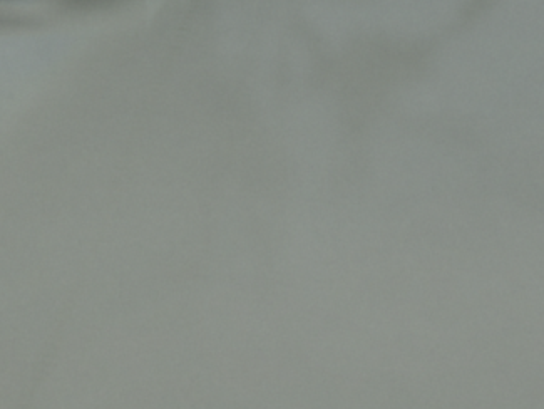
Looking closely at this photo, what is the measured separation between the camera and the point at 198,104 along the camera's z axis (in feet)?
1.017

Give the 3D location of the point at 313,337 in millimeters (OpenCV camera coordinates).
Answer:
(7, 22, 244)

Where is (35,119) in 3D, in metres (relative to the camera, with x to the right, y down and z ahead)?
(-0.048, -0.017, 0.301)

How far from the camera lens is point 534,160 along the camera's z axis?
29.7 cm

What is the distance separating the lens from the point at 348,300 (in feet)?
0.830

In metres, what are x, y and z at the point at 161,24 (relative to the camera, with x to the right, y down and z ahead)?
(-0.025, -0.041, 0.342)

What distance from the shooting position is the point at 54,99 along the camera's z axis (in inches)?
12.16

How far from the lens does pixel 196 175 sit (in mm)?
286

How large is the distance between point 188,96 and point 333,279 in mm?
71

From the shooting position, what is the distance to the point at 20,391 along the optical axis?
22.8cm

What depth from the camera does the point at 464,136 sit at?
0.303m

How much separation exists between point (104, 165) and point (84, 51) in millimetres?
50

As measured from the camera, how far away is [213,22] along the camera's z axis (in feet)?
1.129

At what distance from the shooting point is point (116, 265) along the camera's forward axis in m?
0.258
